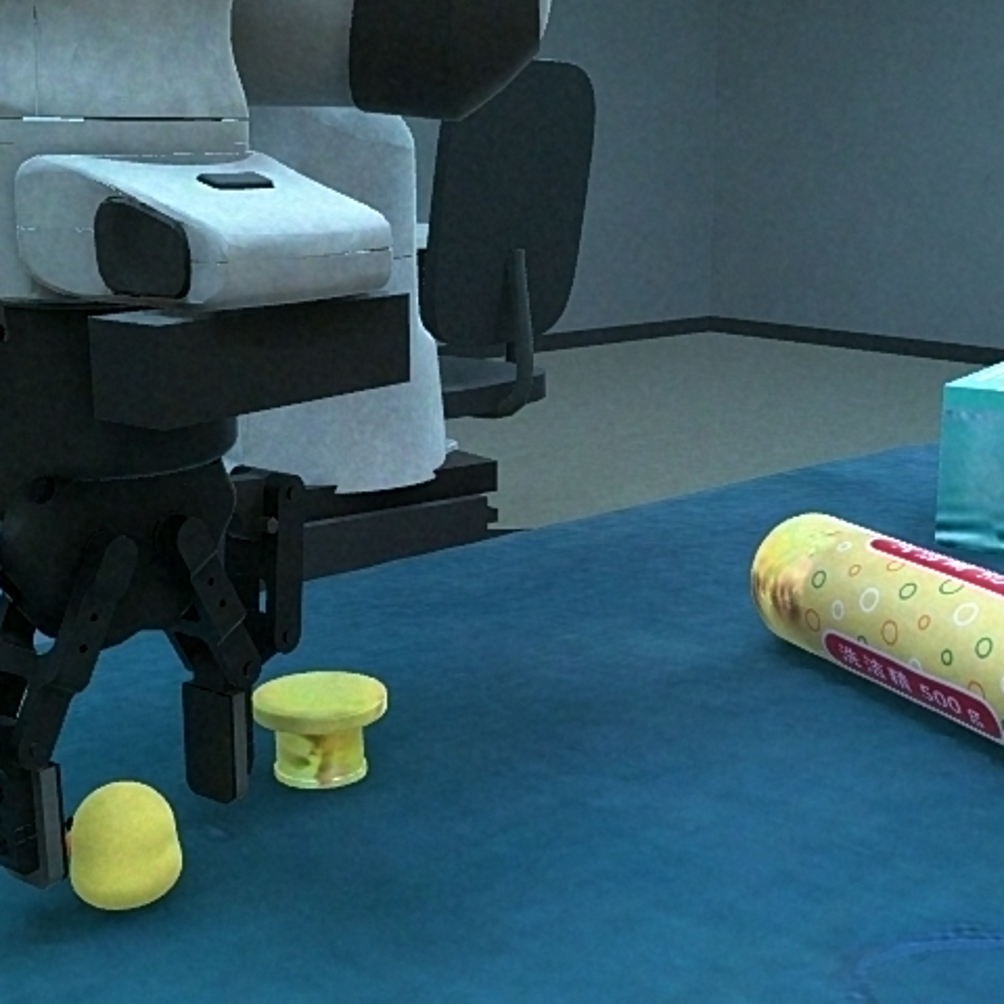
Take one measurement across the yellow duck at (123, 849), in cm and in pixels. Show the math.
Real size ≈ 3.7 cm
Endpoints: (114, 782), (132, 907)
Apparent size = √((132 - 114)² + (907 - 782)²) = 126 px
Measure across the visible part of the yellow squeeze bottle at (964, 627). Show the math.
Real size ≈ 5.8 cm
Endpoints: (932, 709), (988, 571)
Apparent size = √((988 - 932)² + (709 - 571)²) = 149 px
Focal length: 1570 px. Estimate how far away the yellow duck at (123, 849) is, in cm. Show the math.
Depth = focal length × real size / apparent size = 1570 × 3.7 / 126 = 46.1 cm
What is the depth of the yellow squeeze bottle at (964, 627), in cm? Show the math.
Depth = focal length × real size / apparent size = 1570 × 5.8 / 149 = 61.1 cm
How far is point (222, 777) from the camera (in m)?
0.505
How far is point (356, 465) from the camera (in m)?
0.958
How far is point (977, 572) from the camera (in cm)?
61.7
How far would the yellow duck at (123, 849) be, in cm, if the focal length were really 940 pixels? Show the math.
Depth = focal length × real size / apparent size = 940 × 3.7 / 126 = 27.6 cm
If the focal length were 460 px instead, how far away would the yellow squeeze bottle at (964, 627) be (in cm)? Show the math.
Depth = focal length × real size / apparent size = 460 × 5.8 / 149 = 17.9 cm
